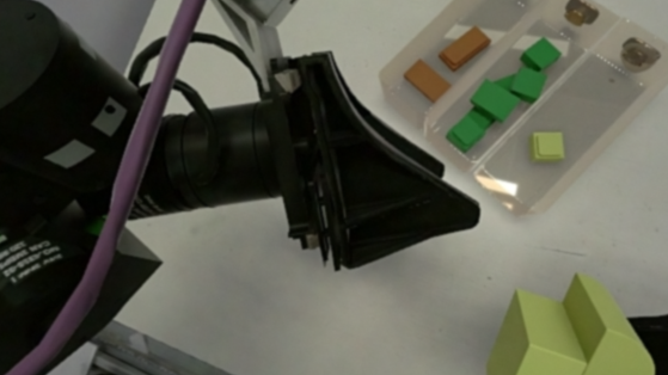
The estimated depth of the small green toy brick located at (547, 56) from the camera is 41 cm.
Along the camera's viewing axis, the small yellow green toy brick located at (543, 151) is 38 cm out.
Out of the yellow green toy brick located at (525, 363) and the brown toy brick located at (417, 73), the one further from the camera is the brown toy brick.
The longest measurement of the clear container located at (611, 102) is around 25 cm.
